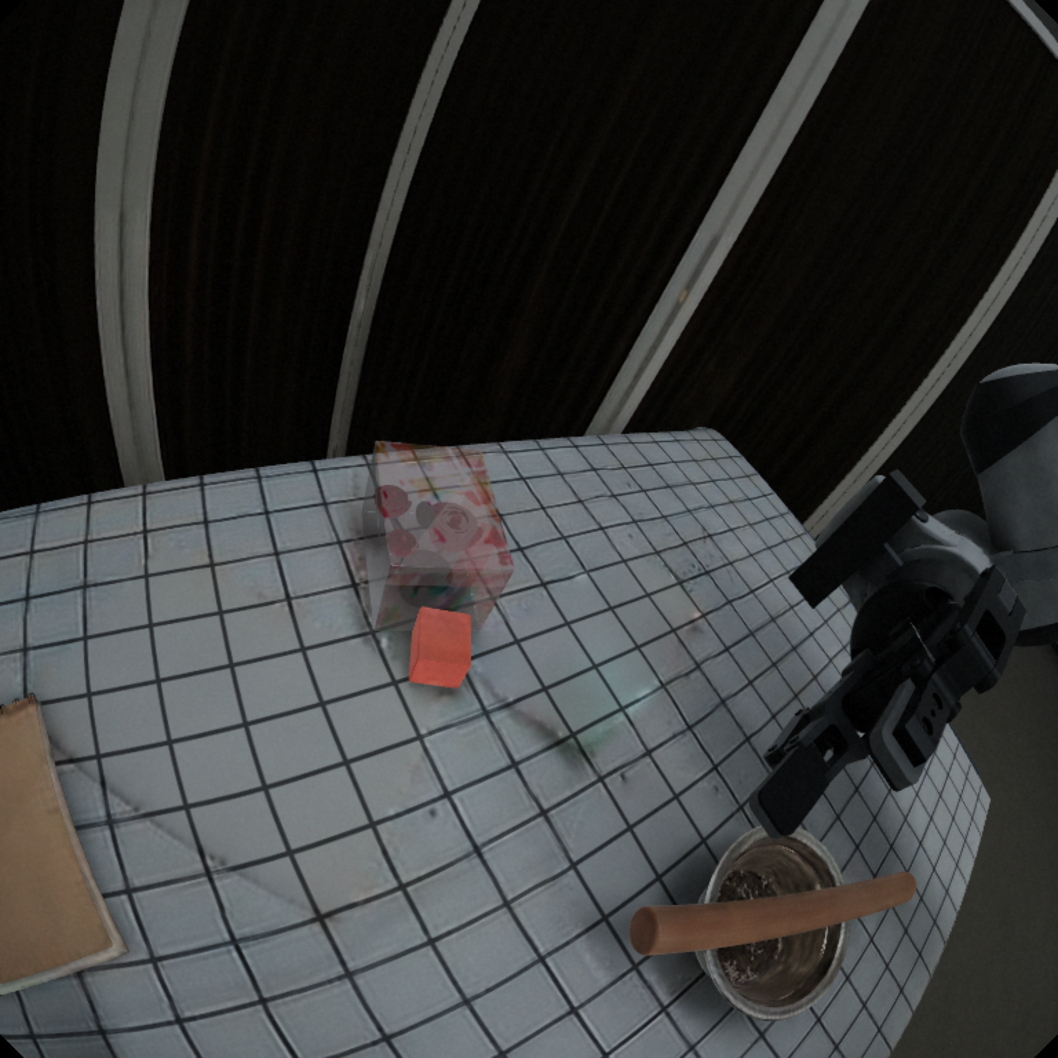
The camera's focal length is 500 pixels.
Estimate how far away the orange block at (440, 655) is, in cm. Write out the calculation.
Actual size ≈ 4.8 cm
Endpoints: (437, 685), (445, 610)
Size in the image = √((445 − 437)² + (685 − 610)²) = 75 px
Distance = focal length × actual size ÷ size in the image = 500 × 4.8 ÷ 75 = 32.0 cm
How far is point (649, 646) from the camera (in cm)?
39.2
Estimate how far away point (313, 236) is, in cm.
62.8
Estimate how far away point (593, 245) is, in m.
0.684
